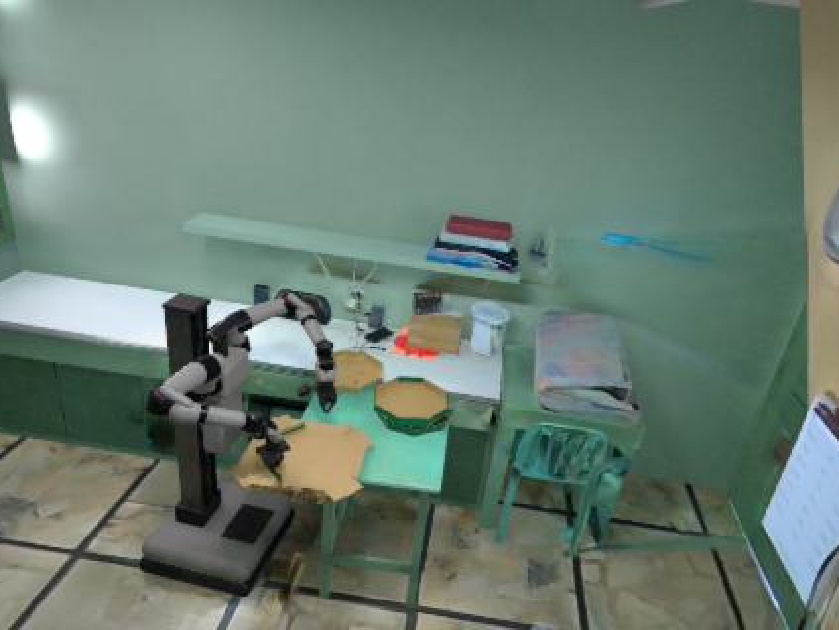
Prompt: Would you mind estimating how wide the folded clothes at (493,237) is? Tell me briefly.
Response: Something like 0.8 feet.

Prompt: The brown cardboard blank at (335,457) or the white lidded bucket at (491,335): which one is nearer the camera? Tell me briefly.
Response: Closer: the brown cardboard blank

